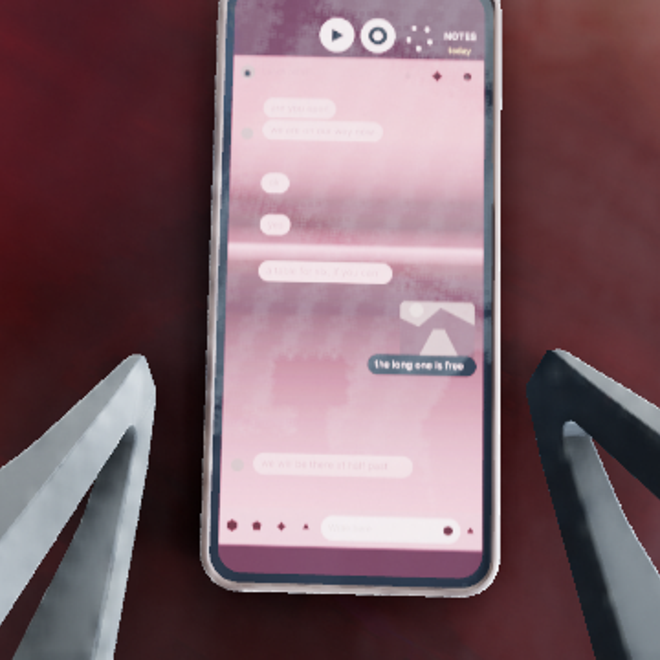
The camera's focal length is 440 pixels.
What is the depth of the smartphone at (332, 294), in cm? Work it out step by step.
Actual span ~ 7.6 cm
Edge pixels: (209, 291), (500, 299)
Apparent span = sqrt((500 - 209)**2 + (299 - 291)**2) = 291 px
Distance from the camera = focal length * actual span / apparent span = 440 * 7.6 / 291 = 11.5 cm
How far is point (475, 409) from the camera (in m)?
0.114
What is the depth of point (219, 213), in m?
0.117
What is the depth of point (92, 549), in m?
0.085
